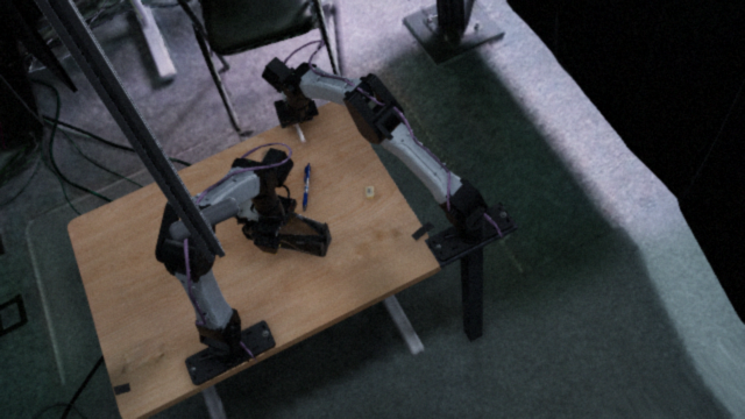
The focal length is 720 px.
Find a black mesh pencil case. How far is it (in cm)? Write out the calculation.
Pixel: (300, 240)
Edges: (299, 252), (310, 219)
Size in the image = sqrt((310 - 299)^2 + (252 - 219)^2) = 35 px
Physical size: about 8.0 cm
Depth = focal length * physical size / size in the image = 720 * 8.0 / 35 = 164.6 cm
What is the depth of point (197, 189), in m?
1.896
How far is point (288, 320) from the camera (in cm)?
165.9
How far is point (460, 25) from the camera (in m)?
2.882
